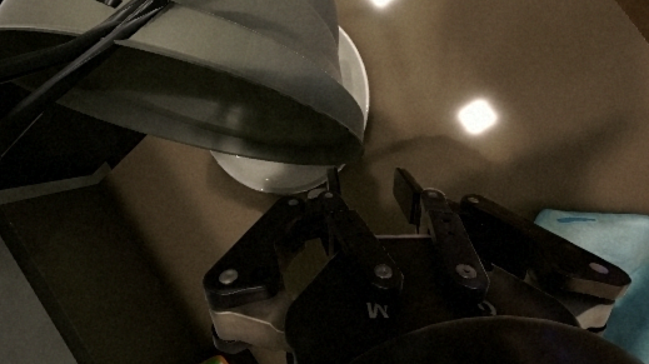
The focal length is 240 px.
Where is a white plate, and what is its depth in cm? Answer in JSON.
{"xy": [260, 173], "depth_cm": 28.7}
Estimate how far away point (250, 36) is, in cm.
9.2
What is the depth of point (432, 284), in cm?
7.7
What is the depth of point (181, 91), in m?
0.24
